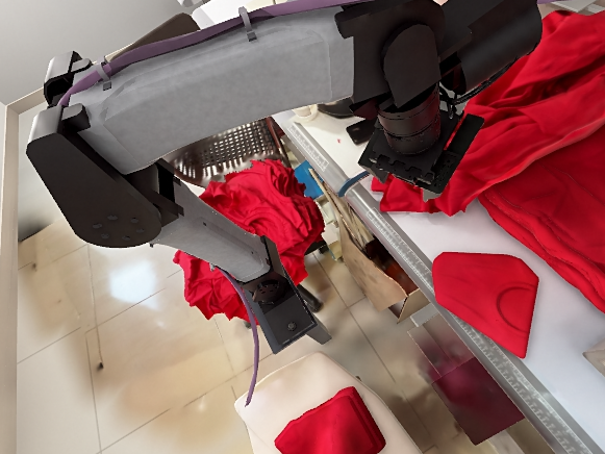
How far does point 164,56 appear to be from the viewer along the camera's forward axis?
18.4 cm

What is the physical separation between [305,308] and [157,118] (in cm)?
43.7

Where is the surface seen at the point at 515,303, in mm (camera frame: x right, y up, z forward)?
(359, -129, 489)

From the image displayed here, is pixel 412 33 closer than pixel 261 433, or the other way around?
pixel 412 33

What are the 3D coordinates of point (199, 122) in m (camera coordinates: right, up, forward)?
(-0.072, 0.073, 0.200)

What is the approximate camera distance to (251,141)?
4.157ft

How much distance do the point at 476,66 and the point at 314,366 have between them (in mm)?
731

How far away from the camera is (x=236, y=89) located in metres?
0.189

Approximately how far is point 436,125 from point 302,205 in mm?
614

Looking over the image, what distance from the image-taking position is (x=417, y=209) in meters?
0.588

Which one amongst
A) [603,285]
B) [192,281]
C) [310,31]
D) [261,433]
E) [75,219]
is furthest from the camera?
[192,281]

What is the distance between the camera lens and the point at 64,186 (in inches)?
7.37

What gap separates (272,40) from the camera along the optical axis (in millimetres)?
177

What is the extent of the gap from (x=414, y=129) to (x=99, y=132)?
0.838ft

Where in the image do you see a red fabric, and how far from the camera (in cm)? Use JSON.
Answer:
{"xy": [463, 291], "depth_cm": 51.4}

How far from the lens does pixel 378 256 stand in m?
0.921

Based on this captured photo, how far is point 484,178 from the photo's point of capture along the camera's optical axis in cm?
49.3

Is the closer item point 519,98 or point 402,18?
point 402,18

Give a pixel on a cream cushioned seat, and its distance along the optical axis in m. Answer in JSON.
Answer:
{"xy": [325, 375], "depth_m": 0.739}
